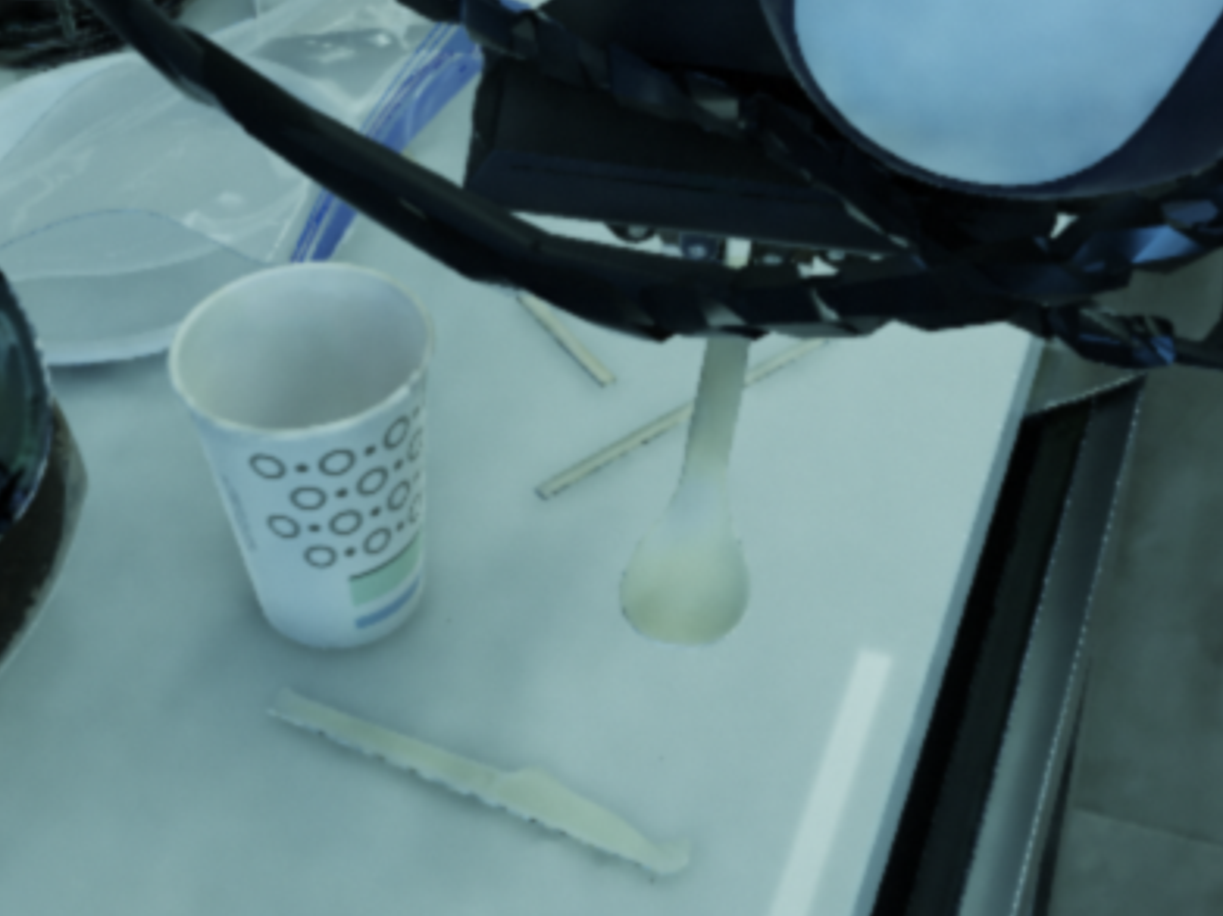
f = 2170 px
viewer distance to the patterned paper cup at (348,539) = 72.3 centimeters.
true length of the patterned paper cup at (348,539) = 13.4 centimeters.
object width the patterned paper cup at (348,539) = 7.3 centimeters.
